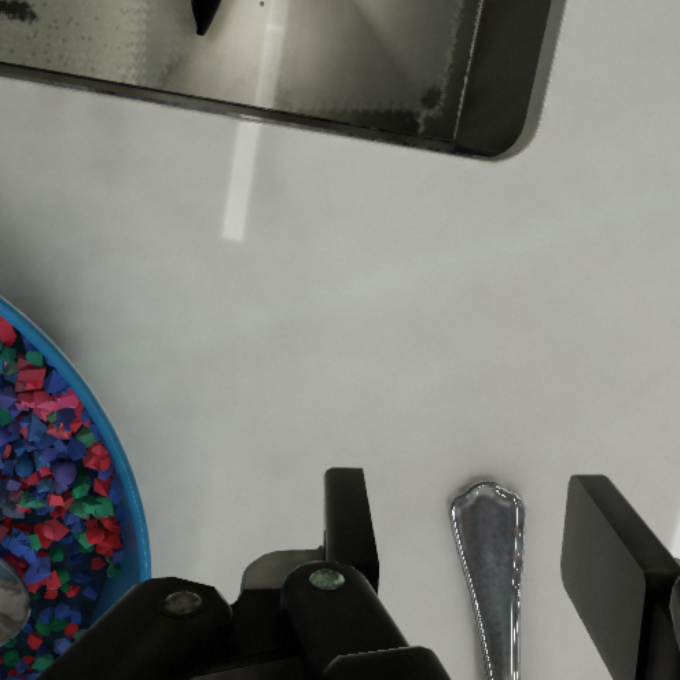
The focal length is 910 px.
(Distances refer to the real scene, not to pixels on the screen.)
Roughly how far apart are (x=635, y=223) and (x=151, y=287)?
0.482ft

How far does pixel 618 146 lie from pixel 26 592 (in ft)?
0.680

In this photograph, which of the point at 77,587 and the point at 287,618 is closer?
the point at 287,618

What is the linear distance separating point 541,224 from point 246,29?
0.210 m

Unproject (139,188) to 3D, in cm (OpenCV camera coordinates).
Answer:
(-6.0, -4.5, 27.0)

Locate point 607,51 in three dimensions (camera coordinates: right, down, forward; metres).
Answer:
(0.077, -0.083, 0.262)

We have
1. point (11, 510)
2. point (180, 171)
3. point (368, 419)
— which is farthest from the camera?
point (368, 419)

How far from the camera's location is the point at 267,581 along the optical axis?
0.129 m

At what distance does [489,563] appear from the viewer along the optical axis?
0.979 feet

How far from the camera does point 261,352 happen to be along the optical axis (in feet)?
0.928

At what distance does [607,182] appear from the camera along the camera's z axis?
10.68 inches

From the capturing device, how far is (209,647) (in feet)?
0.356

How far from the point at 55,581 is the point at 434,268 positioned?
14.1 cm

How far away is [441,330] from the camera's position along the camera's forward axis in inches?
11.10

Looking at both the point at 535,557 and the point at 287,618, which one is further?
the point at 535,557

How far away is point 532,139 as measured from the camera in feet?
0.880

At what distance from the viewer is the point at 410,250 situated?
276mm

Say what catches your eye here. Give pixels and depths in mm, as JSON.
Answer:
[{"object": "blue bowl", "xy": [138, 539], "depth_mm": 225}]
